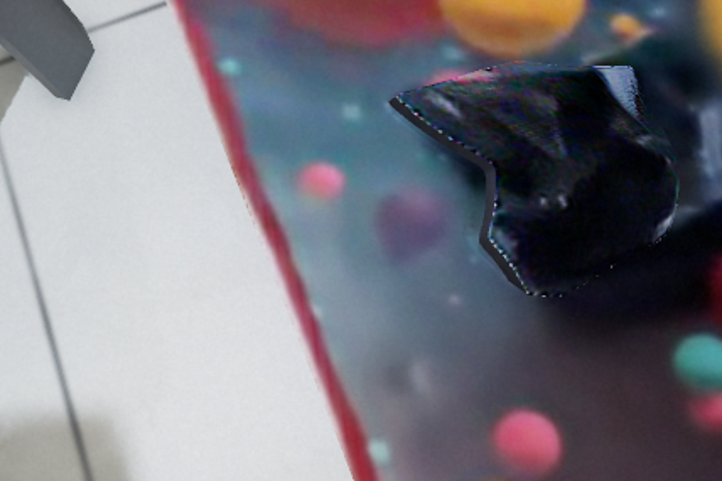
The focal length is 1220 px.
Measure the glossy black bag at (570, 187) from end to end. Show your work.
Real span ≈ 11.5 cm
Endpoints: (499, 65), (615, 264)
Span in the image = √((615 - 499)² + (264 - 65)²) = 230 px
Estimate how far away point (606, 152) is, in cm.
55.3
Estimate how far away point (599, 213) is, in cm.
55.1
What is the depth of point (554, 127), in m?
0.574
